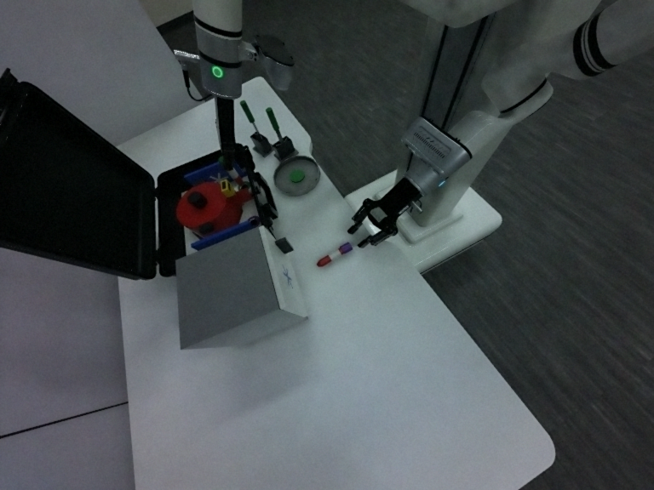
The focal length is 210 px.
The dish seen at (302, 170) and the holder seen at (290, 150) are 3 inches apart.
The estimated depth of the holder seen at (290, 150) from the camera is 24 inches.
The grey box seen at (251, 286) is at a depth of 11 inches.
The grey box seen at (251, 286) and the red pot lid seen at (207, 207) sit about 10 inches from each other.
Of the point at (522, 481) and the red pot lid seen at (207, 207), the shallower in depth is the point at (522, 481).
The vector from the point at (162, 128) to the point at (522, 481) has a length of 48 inches.
